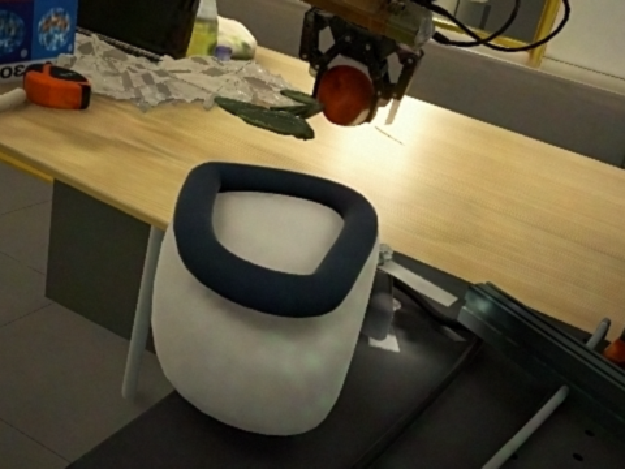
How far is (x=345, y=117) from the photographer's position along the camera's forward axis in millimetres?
863

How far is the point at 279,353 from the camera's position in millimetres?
299

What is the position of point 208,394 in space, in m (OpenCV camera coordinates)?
(-0.043, 0.066, 0.308)

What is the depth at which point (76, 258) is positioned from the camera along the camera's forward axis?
92.92 inches

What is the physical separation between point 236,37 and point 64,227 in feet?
3.715

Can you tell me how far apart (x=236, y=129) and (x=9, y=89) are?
0.307 meters

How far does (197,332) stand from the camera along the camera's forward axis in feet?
1.007

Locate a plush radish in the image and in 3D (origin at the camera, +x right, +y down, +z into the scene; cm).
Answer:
(339, 86), at (3.1, -17.0, 85.2)

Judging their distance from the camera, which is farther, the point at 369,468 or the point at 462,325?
the point at 462,325

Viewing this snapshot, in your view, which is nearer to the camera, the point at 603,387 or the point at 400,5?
the point at 603,387

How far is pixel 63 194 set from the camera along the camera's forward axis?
231.1 cm

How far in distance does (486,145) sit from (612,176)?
0.746ft

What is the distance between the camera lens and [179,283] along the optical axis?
32.5cm

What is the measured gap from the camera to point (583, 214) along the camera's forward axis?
1054 mm

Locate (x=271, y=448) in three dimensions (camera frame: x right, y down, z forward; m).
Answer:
(-0.019, 0.097, 0.335)

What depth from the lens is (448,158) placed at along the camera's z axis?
3.830 ft

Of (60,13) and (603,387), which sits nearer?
(603,387)

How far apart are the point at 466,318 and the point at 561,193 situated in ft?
2.435

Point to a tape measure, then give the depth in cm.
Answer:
[47, 78], 95.3 cm
